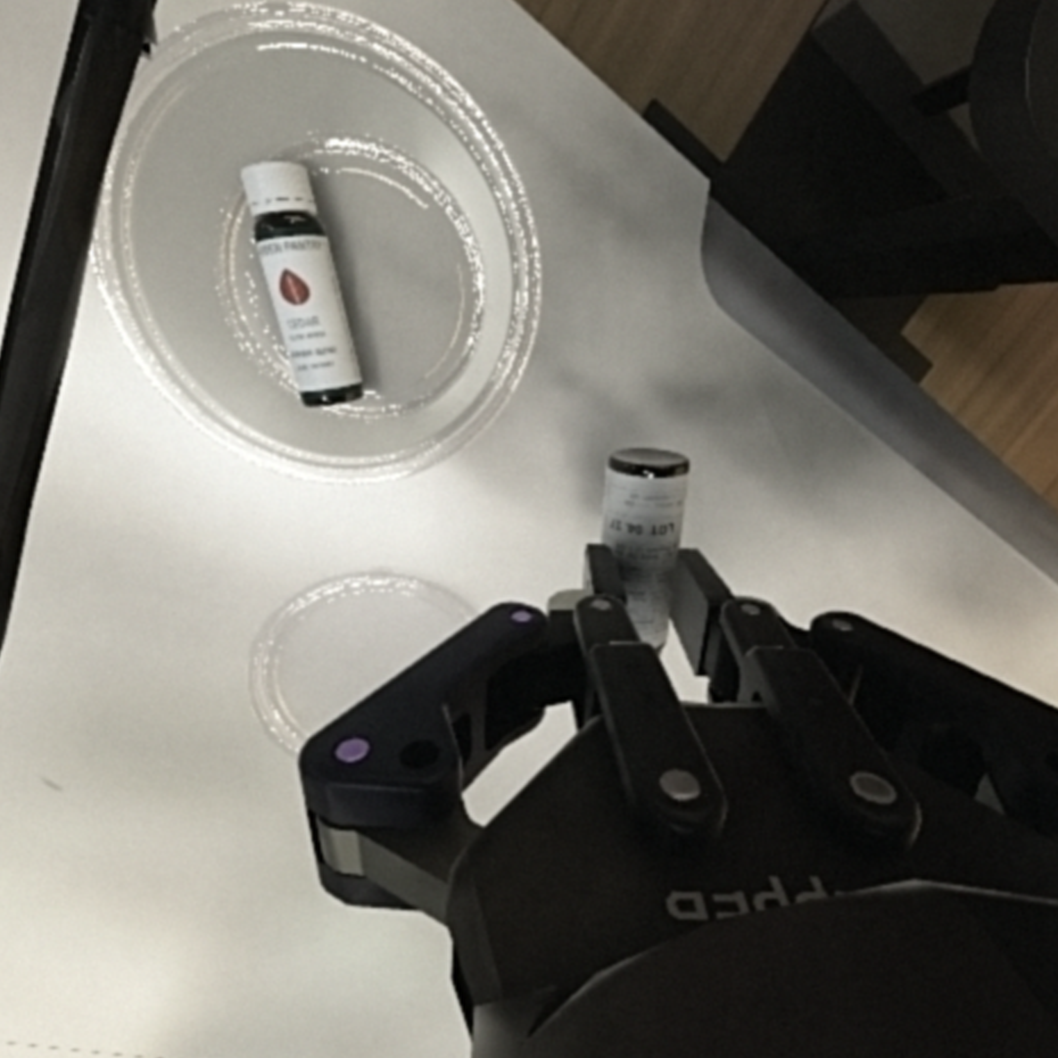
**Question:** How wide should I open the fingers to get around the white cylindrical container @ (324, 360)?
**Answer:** 2.3 cm

